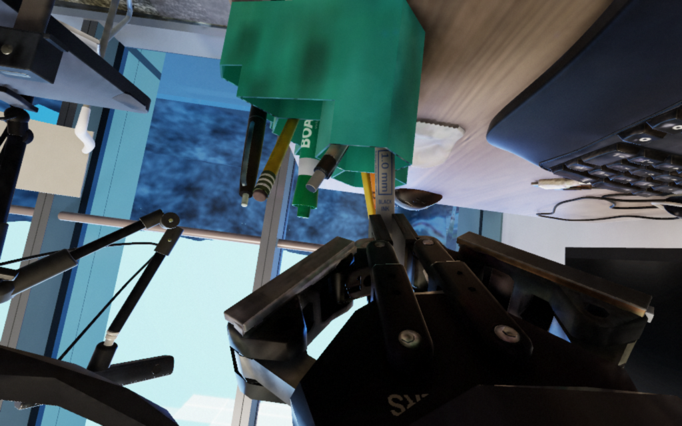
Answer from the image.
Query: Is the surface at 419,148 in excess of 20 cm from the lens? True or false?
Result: True.
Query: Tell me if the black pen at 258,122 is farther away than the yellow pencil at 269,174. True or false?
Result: True.
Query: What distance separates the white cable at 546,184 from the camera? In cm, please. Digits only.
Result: 42.3
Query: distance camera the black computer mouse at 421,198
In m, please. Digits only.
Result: 0.601
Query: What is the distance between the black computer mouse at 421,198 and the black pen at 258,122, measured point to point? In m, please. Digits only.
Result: 0.480
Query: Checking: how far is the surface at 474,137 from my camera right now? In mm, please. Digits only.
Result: 319
